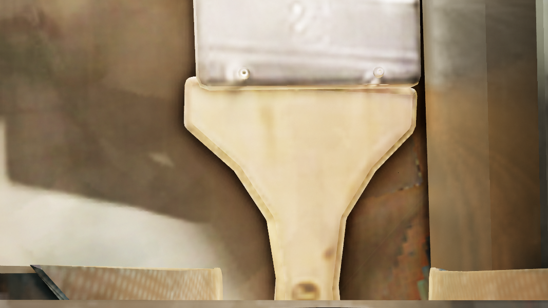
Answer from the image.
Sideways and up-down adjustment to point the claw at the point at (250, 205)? Left 2.1 cm, up 1.3 cm.
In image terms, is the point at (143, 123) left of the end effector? Yes.
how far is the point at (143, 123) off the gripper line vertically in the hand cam Up 3.7 cm.
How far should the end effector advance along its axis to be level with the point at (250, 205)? ~3.2 cm.
